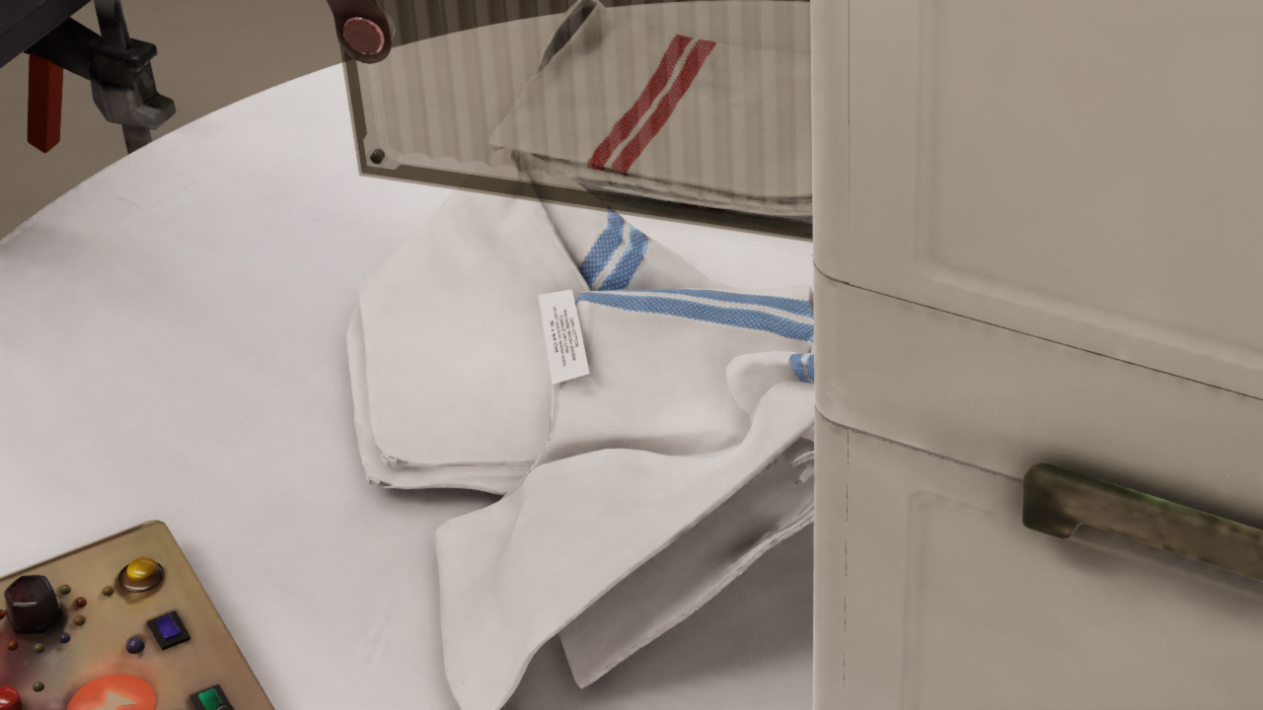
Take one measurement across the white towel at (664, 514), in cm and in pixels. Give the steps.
Physical size: about 19.9 cm
Opposite edges: (443, 647), (811, 426)
Apparent size = sqrt((811 - 443)^2 + (647 - 426)^2) = 429 px
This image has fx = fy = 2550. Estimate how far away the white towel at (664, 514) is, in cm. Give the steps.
Distance from the camera = focal length * physical size / apparent size = 2550 * 19.9 / 429 = 118.3 cm
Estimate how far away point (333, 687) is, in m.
1.166
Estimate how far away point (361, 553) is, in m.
1.233
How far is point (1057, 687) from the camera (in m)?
0.910
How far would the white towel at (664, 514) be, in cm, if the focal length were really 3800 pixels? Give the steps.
Distance from the camera = focal length * physical size / apparent size = 3800 * 19.9 / 429 = 176.3 cm
